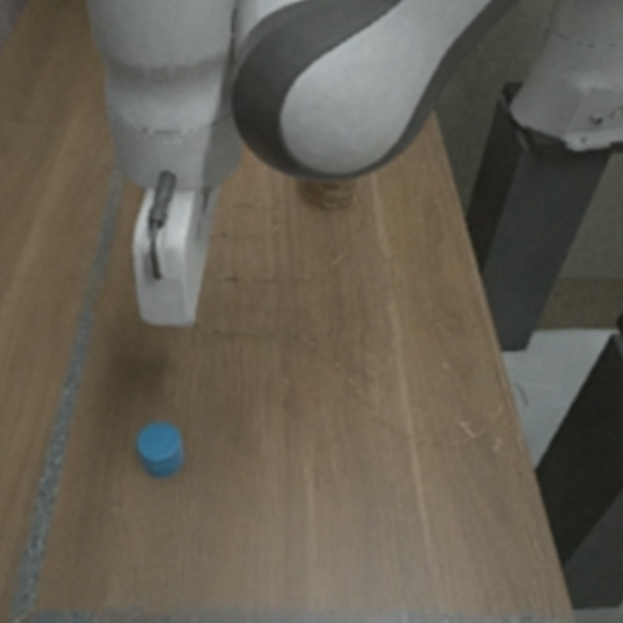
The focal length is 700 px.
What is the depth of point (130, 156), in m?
0.450
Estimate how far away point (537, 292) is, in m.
1.282
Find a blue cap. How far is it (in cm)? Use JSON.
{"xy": [156, 437], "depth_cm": 65.7}
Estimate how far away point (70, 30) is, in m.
1.266
